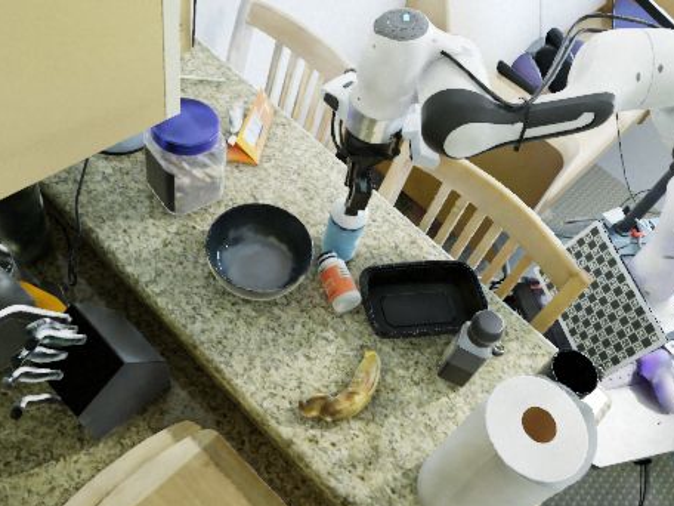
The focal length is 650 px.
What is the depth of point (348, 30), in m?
2.010
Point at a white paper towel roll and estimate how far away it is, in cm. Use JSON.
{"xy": [481, 468], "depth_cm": 79.4}
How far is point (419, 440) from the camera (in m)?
1.040
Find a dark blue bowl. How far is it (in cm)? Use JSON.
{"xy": [277, 246], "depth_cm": 117.7}
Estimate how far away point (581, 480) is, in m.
2.121
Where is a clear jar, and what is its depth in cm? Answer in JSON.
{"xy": [200, 179], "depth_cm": 113.1}
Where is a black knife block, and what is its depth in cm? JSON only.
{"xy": [93, 345], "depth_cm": 91.5}
